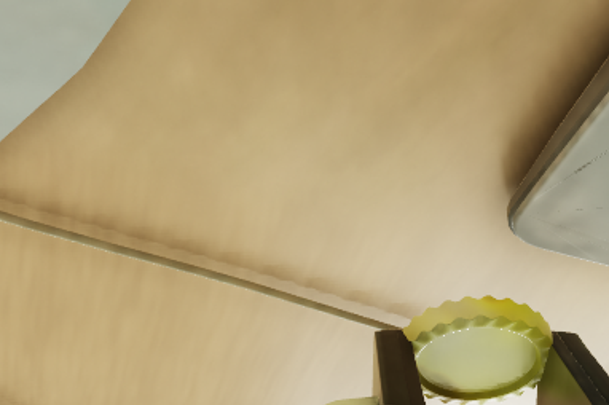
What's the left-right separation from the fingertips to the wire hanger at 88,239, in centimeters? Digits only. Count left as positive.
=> 8.7
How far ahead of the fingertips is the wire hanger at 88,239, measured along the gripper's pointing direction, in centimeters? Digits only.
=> 2.2
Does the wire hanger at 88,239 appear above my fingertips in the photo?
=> yes
